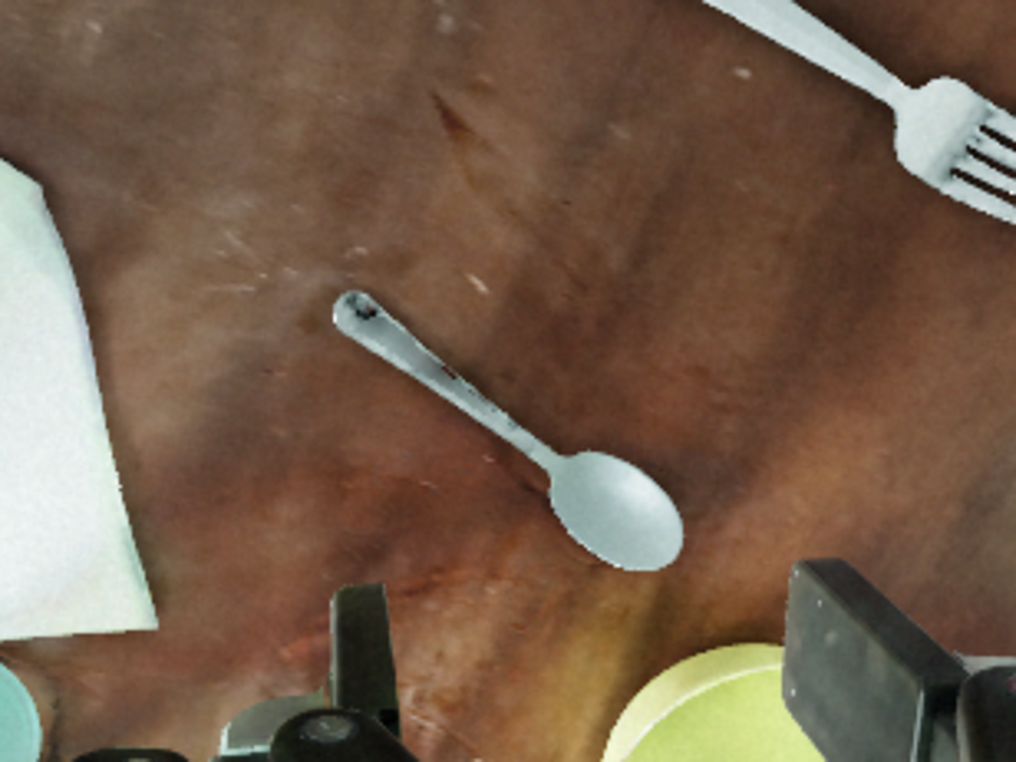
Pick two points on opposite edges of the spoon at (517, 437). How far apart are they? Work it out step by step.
Physical size: about 13.5 cm
Edges: (336, 302), (675, 556)
Size in pixels = sqrt((675 - 336)^2 + (556 - 302)^2) = 424 px
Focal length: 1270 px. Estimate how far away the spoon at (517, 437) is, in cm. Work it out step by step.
Depth = focal length * physical size / size in pixels = 1270 * 13.5 / 424 = 40.4 cm
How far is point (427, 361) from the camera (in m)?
0.398
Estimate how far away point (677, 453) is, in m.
0.413
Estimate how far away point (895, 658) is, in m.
0.137
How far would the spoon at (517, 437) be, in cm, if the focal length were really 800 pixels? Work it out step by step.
Depth = focal length * physical size / size in pixels = 800 * 13.5 / 424 = 25.5 cm
